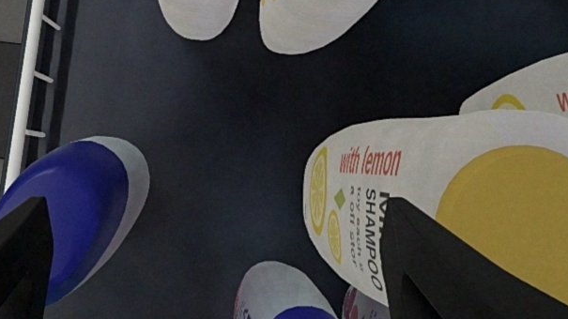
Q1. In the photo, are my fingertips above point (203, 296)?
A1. Yes.

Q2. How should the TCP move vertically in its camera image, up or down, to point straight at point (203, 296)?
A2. down

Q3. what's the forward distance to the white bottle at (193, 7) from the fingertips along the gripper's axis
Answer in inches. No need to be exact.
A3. 6

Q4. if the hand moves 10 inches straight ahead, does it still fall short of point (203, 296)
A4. No.

